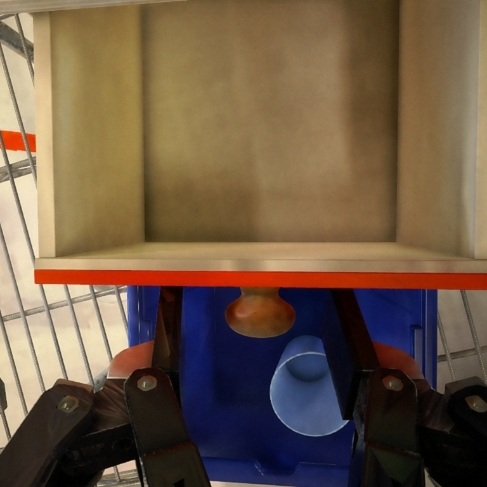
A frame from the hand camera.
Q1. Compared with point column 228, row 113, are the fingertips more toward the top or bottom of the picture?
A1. bottom

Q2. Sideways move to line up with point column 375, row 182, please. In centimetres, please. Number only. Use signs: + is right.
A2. 5.2

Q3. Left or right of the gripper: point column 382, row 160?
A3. right

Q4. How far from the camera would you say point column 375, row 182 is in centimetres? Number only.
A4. 20.0

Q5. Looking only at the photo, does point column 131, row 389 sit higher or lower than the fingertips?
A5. lower

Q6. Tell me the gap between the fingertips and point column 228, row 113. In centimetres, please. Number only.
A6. 8.5

